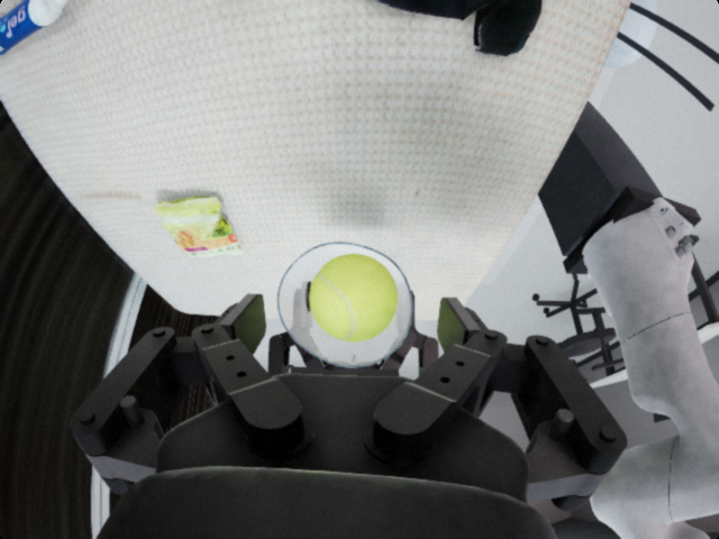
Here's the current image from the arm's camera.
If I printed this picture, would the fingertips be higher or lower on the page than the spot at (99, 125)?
Lower
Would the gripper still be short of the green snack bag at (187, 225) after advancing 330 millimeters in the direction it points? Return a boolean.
False
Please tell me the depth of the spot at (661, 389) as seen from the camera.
198 millimeters
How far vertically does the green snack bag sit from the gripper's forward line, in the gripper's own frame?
Up by 23 millimeters
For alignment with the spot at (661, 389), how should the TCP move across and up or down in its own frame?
Right by 327 millimeters, down by 117 millimeters
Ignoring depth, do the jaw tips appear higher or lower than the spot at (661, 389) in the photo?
Higher
